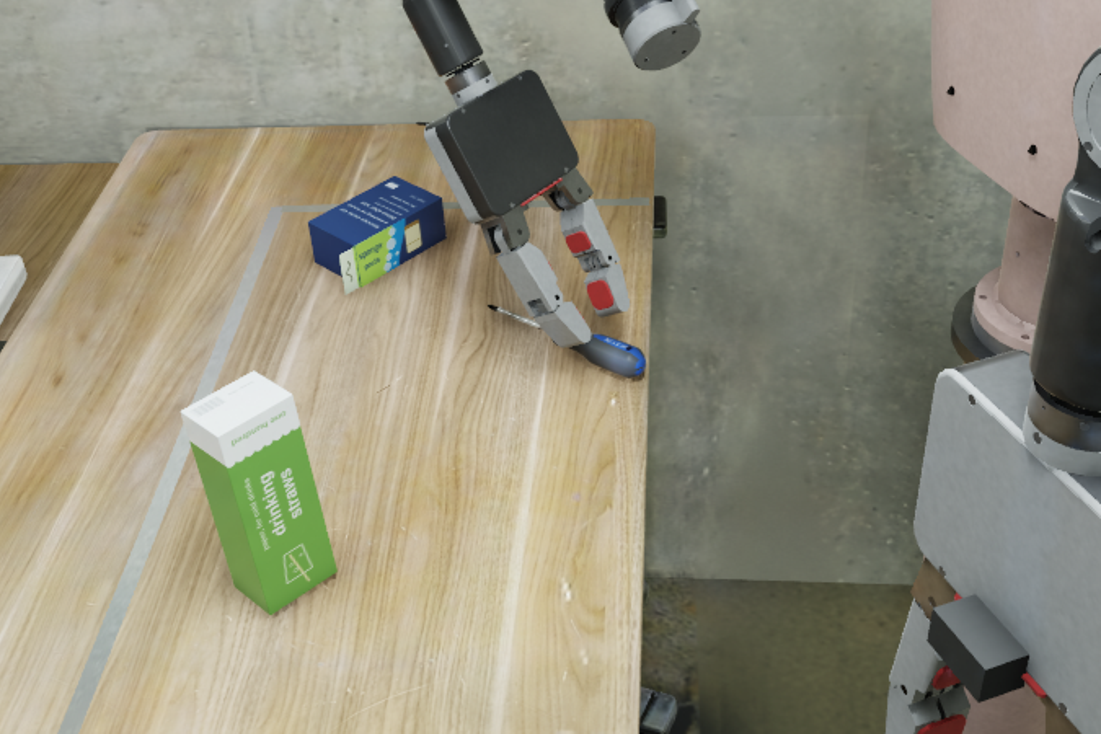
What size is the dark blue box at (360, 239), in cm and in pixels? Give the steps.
Physical span ≈ 17.1 cm
Edge pixels: (316, 263), (441, 197)
Span in the image = sqrt((441 - 316)^2 + (263 - 197)^2) = 141 px
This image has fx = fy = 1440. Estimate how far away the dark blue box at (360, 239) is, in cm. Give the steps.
Distance from the camera = focal length * physical span / span in the image = 1440 * 17.1 / 141 = 174.6 cm
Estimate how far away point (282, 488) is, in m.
1.226
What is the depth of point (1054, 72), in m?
0.959
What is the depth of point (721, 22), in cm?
189.1
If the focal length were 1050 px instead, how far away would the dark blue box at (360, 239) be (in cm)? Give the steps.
Distance from the camera = focal length * physical span / span in the image = 1050 * 17.1 / 141 = 127.3 cm
